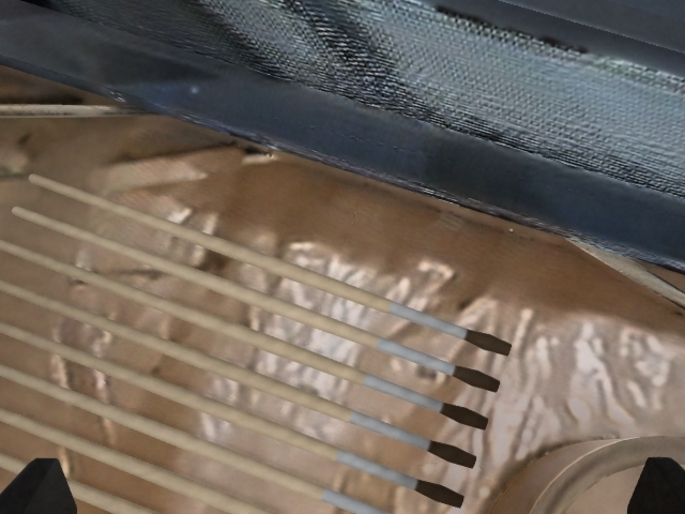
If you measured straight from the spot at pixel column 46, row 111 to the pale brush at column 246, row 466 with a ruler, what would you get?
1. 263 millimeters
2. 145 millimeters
2
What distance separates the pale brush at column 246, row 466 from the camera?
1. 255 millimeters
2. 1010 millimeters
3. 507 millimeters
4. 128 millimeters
1
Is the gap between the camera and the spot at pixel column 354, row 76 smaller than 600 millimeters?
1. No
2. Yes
2
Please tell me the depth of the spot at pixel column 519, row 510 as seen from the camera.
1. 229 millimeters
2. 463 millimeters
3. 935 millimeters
1
